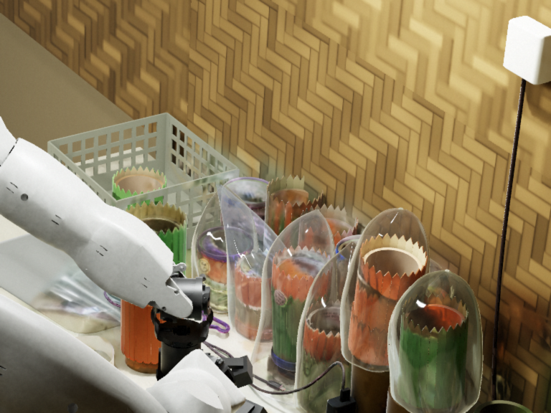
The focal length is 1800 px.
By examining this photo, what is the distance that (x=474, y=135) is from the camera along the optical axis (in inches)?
100.46

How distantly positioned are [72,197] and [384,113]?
0.541 m

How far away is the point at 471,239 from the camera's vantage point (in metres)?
2.616

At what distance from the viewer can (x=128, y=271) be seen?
246.2 centimetres

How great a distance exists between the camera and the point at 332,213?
9.486 ft

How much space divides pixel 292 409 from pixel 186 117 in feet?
2.369

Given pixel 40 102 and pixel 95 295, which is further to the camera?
pixel 40 102

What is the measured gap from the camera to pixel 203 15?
311.2cm

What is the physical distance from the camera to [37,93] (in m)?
3.818

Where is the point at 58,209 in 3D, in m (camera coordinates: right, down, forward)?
(-0.293, 0.003, 2.430)

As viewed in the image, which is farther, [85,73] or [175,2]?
[85,73]

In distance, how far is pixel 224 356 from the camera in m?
2.852

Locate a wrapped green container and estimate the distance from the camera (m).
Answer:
(446, 371), 2.433 m

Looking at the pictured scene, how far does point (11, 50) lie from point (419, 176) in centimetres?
145.8

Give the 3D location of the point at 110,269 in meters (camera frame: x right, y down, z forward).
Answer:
(-0.226, 0.086, 2.461)

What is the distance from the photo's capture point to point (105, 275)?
2.463 m

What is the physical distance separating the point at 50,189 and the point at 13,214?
0.203ft

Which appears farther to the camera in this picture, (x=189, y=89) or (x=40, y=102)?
(x=40, y=102)
